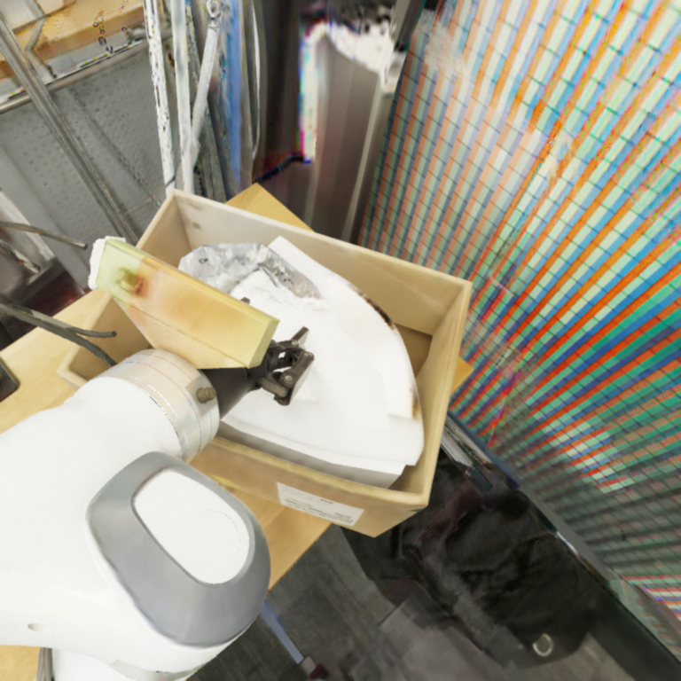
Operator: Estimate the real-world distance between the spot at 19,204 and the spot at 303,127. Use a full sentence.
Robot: A straight line from the spot at 19,204 to the spot at 303,127 would be 2.7 feet long.
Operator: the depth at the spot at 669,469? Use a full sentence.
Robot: The depth of the spot at 669,469 is 3.3 feet.
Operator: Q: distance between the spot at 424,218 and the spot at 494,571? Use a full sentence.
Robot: As the crow flies, the spot at 424,218 to the spot at 494,571 is 3.6 feet.
